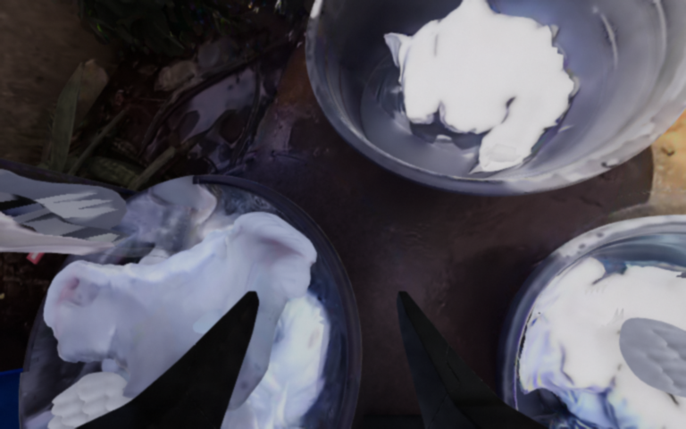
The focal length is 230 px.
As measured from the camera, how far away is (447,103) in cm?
46.1

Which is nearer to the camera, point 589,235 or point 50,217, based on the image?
point 50,217

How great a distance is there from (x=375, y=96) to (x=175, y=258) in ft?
1.761

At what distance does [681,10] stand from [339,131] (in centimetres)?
49.6

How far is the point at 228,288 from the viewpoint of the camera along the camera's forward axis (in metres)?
0.325

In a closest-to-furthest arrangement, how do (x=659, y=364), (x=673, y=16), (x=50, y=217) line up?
(x=50, y=217) < (x=659, y=364) < (x=673, y=16)

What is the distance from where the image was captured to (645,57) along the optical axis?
0.338 meters

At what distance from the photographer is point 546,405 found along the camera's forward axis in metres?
0.406

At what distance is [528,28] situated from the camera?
44.5 centimetres

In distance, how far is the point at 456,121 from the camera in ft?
1.547

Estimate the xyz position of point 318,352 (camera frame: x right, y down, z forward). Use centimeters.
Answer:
(-3.3, 18.5, 30.5)

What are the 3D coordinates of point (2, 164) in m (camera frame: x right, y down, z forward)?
(-0.381, -0.055, 0.255)

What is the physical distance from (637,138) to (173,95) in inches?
40.19

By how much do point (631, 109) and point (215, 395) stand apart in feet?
1.837

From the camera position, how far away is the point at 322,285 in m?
0.327

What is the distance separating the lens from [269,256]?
11.75 inches

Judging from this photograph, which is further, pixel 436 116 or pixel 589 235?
pixel 436 116
